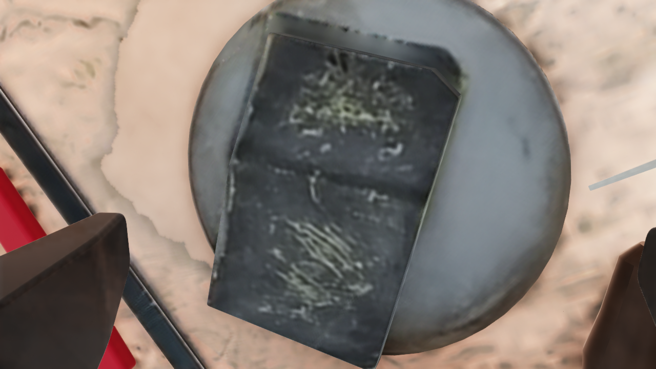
Q: Should the hand be moved left or right to match up with the awl located at (634, 171)?
A: Right.
Q: Along the gripper's pointing direction, how far is the fingertip plane from the black metal strip located at (46, 175)?
A: 15 cm.
Q: how far do my fingers have to go to hit the surface at (266, 273), each way
A: Left 3 cm, down 7 cm, forward 11 cm.
